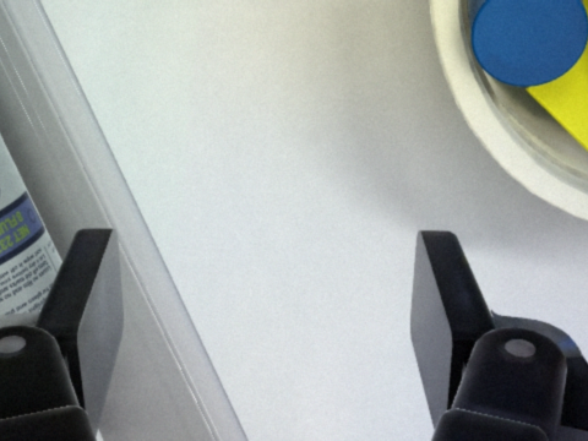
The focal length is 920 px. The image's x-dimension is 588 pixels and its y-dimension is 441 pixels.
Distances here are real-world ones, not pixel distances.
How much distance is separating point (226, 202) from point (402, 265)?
68mm

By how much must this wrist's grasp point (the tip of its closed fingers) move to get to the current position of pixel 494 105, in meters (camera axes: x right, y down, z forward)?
(0.063, -0.041, 0.096)

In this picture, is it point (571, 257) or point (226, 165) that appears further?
point (571, 257)

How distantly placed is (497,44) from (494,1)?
0.01 m

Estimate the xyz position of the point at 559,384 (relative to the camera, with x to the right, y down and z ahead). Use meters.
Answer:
(0.033, 0.020, 0.116)

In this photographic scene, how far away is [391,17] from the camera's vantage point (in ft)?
1.02

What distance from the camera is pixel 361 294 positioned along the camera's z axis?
334 mm

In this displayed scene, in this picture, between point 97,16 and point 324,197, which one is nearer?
point 97,16

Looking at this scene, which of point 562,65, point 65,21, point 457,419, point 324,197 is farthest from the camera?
point 324,197

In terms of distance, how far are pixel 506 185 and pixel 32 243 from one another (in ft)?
0.54

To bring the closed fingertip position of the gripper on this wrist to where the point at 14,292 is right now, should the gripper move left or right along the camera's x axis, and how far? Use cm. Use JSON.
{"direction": "left", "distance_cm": 7.6}

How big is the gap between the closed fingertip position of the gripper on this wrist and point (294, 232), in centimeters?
15.5

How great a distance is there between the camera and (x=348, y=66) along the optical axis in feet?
1.03

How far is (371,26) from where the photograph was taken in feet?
1.02

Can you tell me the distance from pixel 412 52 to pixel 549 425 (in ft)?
0.73

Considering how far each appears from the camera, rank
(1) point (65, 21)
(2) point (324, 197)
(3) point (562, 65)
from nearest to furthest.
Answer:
(3) point (562, 65) < (1) point (65, 21) < (2) point (324, 197)

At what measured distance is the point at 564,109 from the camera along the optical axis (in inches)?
10.78

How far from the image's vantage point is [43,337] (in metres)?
0.12

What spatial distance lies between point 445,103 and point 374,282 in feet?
0.22

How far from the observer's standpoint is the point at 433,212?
12.97 inches

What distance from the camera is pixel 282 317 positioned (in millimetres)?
333

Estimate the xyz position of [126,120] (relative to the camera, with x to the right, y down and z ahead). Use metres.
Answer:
(-0.056, -0.033, 0.308)

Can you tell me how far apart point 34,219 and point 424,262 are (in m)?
0.16

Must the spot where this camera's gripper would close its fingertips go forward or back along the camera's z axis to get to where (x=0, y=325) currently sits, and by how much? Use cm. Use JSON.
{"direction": "back", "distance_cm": 3.5}

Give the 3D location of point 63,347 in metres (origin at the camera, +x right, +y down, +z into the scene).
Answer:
(-0.033, 0.018, 0.130)

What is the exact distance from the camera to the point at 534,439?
0.322ft

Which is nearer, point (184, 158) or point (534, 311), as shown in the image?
point (184, 158)
